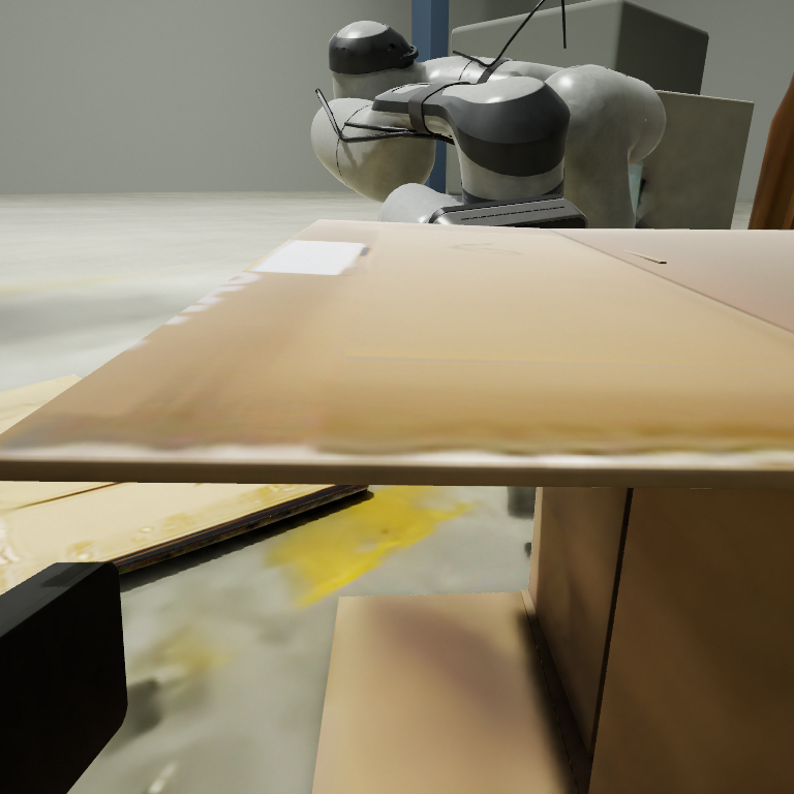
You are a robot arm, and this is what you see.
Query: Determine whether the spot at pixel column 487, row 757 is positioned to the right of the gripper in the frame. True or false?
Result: true
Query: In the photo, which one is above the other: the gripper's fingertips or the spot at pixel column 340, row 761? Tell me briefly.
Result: The gripper's fingertips appear above the spot at pixel column 340, row 761 in the photo.
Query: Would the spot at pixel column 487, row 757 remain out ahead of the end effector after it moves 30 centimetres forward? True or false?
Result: false
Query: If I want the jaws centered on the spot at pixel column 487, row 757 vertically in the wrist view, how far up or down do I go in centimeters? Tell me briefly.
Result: Target offset 18.4 centimetres down.
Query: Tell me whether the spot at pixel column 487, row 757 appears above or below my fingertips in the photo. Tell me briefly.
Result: The spot at pixel column 487, row 757 appears below the fingertips in the photo.
